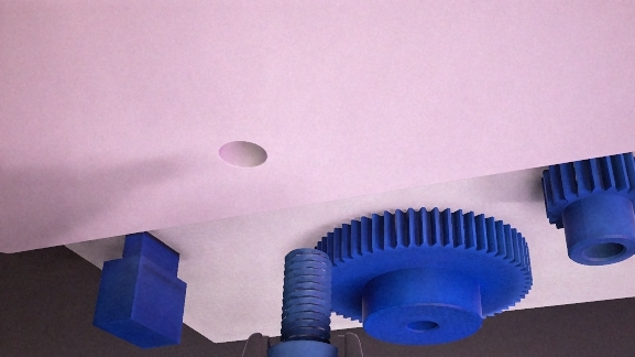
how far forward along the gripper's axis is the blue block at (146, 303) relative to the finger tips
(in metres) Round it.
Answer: 0.05 metres
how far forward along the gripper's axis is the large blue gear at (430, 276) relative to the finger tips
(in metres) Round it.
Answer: 0.06 metres
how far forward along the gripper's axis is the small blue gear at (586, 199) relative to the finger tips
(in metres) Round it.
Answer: 0.05 metres
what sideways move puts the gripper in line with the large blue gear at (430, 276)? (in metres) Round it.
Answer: 0.03 metres to the right
